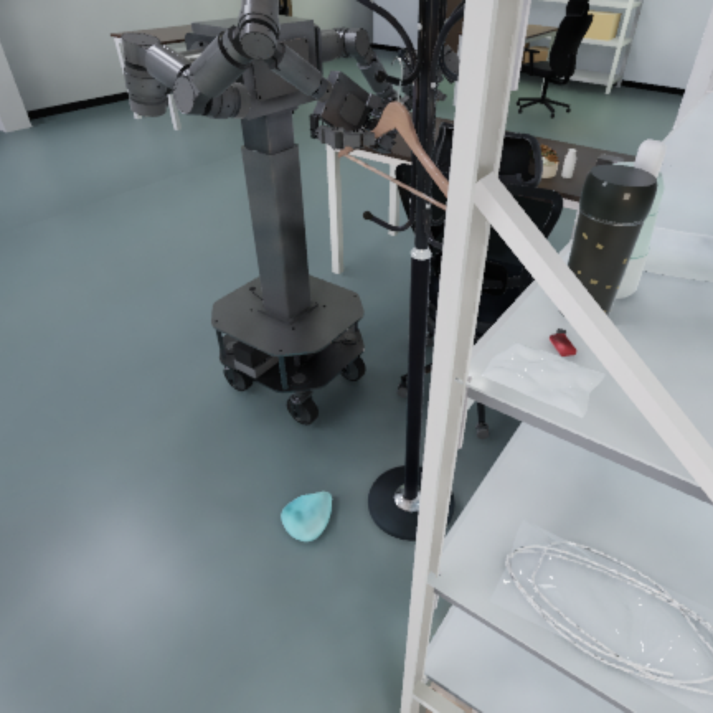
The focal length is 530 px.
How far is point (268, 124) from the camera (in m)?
1.623
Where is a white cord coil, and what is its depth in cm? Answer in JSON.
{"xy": [626, 641], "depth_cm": 79.4}
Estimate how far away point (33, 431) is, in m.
2.102
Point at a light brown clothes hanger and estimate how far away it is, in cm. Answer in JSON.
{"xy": [390, 114], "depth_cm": 101.5}
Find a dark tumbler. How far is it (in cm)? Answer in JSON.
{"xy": [613, 193], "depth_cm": 60.2}
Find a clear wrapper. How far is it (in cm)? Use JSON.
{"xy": [566, 378], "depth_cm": 61.9}
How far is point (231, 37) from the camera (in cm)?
97.2
